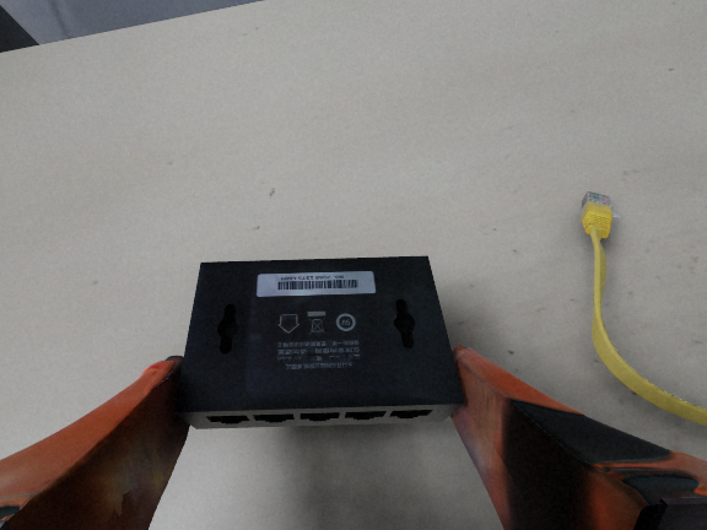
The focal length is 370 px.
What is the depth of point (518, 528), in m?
0.08
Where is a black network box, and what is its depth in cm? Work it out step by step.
Position in the image: (265, 342)
Opposite edges: (185, 346), (447, 338)
Size in the image = √((447 − 185)² + (346 − 338)²) = 262 px
True size ≈ 8.2 cm
Depth = focal length × true size / size in the image = 370 × 8.2 / 262 = 11.6 cm
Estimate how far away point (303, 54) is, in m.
0.30
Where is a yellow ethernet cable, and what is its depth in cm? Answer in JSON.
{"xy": [595, 204], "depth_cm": 18.2}
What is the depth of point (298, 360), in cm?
11.1
